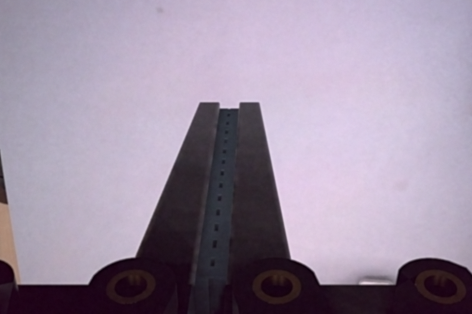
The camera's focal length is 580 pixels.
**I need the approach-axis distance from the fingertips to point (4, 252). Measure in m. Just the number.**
0.231

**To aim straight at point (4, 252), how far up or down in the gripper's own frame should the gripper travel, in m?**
0.215 down

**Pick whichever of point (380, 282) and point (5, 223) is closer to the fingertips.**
point (380, 282)

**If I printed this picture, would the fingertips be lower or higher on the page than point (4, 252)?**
higher

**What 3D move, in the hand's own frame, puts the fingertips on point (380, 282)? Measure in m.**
0.080 to the right, 0.170 down, 0.147 forward

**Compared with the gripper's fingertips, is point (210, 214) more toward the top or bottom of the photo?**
bottom

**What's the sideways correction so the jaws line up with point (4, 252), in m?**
0.186 to the left

